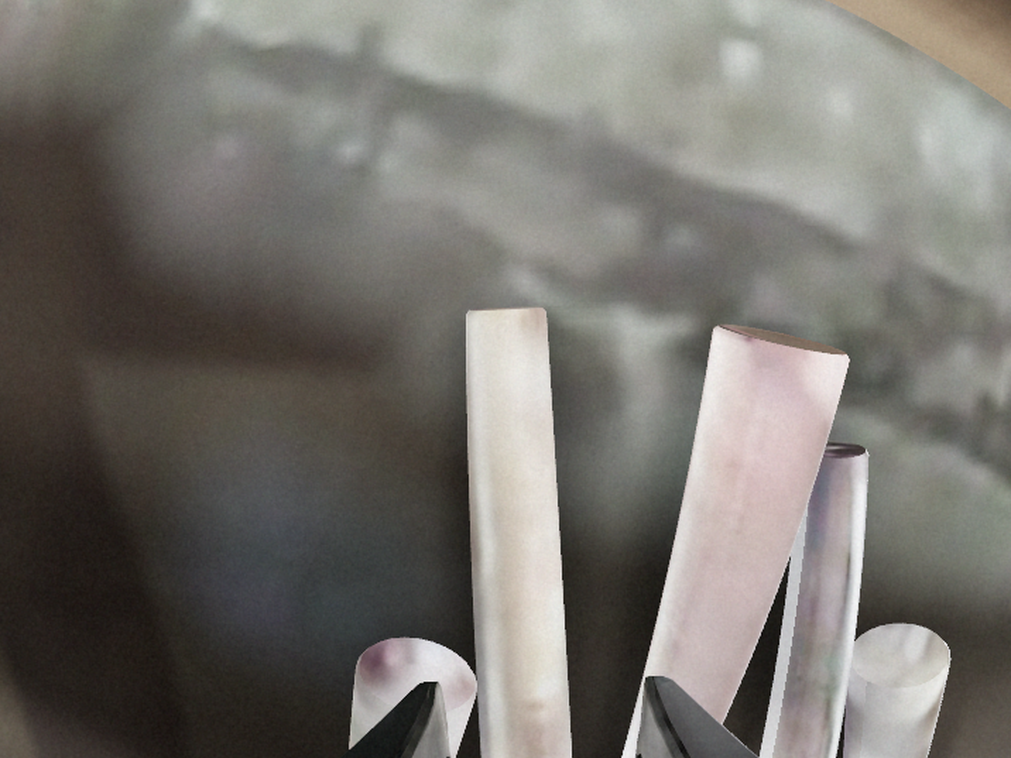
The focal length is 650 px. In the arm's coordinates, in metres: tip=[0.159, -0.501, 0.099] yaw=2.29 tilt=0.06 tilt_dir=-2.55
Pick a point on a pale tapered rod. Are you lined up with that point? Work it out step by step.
Pale tapered rod: at (520, 654)
Going straight down, the gripper lands at: (537, 653)
Gap right in the image ≈ -0.003 m
Gap up in the image ≈ 0.000 m
Image right, in the arm's axes = (cos(yaw), sin(yaw)) = (cos(2.29), sin(2.29)) = (-0.659, 0.752)
Image up, in the arm's axes = (-sin(yaw), cos(yaw)) = (-0.752, -0.659)
Move = gap right × image right + gap up × image up = -0.003 × (-0.659, 0.752) + 0.000 × (-0.752, -0.659) = (0.002, -0.002) m
Goal = tip + move = (0.159, -0.501) + (0.002, -0.002) = (0.161, -0.503) m
Distance to move = √(0.002² + (-0.002)²) = 0.003 m
Lined up (within 0.02 m)? 0.003 < 0.02, so yes
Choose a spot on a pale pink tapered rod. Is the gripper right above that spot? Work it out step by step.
Pale pink tapered rod: at (702, 621)
Going straight down, the gripper lands at: (537, 653)
Gap right in the image ≈ 0.029 m
Gap up in the image ≈ 0.006 m
Image right, in the arm's axes = (cos(yaw), sin(yaw)) = (cos(2.29), sin(2.29)) = (-0.659, 0.752)
Image up, in the arm's axes = (-sin(yaw), cos(yaw)) = (-0.752, -0.659)
Move = gap right × image right + gap up × image up = 0.029 × (-0.659, 0.752) + 0.006 × (-0.752, -0.659) = (-0.024, 0.018) m
Goal = tip + move = (0.159, -0.501) + (-0.024, 0.018) = (0.135, -0.483) m
Distance to move = √((-0.024)² + 0.018²) = 0.030 m
Lined up (within 0.02 m)? 0.030 ≥ 0.02, so no
